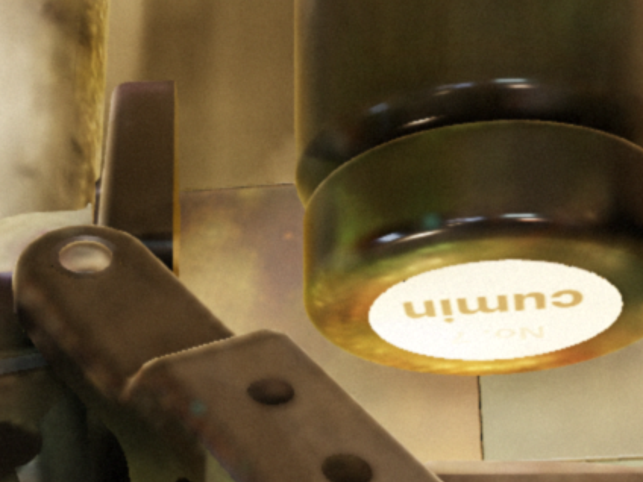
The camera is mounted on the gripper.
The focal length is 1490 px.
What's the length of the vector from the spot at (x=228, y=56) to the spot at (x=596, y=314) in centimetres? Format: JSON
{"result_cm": 9.5}
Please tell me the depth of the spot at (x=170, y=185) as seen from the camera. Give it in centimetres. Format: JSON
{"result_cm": 13.8}
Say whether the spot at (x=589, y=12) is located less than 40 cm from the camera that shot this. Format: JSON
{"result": true}
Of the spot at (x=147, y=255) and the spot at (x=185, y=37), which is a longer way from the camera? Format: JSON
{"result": "spot at (x=185, y=37)"}
